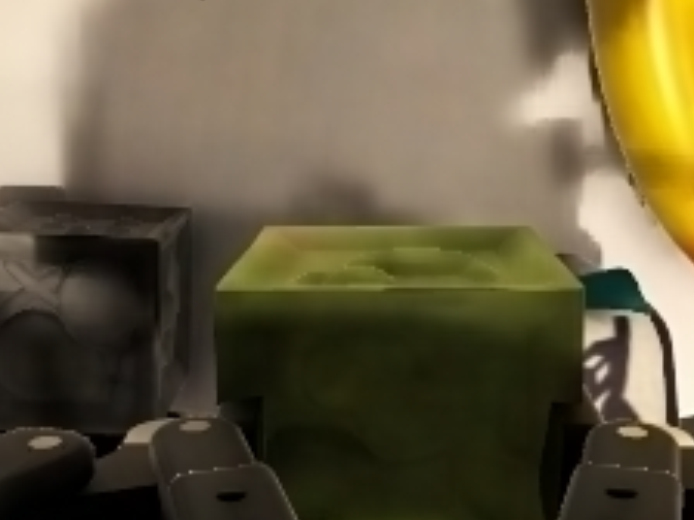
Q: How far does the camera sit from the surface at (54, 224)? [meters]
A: 0.307 meters.
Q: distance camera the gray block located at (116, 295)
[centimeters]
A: 28.5 centimeters.
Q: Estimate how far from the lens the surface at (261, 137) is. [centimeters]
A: 33.0 centimeters.
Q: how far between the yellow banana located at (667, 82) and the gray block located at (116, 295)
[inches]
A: 6.3 inches.
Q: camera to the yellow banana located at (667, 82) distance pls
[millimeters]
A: 292 millimeters.
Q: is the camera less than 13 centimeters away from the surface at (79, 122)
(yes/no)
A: No.
